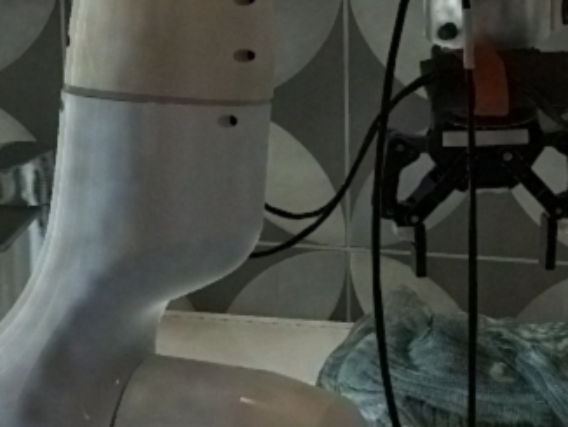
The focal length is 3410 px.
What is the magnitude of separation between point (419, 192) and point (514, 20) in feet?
0.489

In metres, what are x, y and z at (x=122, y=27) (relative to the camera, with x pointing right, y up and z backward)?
(-0.082, 0.094, -1.733)

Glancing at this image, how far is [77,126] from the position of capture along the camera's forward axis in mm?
1755

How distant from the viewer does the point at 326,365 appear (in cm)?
247.0

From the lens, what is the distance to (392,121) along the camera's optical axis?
259.6cm

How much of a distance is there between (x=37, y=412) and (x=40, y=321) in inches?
1.85

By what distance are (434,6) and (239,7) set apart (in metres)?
0.568

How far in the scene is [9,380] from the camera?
1.776m

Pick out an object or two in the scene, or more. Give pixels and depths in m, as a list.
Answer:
- chrome tap handle (27, 176): 2.596 m

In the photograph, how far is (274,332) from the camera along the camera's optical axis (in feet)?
8.690

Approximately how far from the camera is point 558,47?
2.545m

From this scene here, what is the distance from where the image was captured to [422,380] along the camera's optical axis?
7.820ft

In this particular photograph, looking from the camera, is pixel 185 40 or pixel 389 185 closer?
pixel 185 40

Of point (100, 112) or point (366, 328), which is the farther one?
point (366, 328)

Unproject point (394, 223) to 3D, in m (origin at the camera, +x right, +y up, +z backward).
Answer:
(0.076, -0.007, -2.355)

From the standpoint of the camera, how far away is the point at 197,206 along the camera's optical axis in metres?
1.742

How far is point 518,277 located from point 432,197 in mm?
288
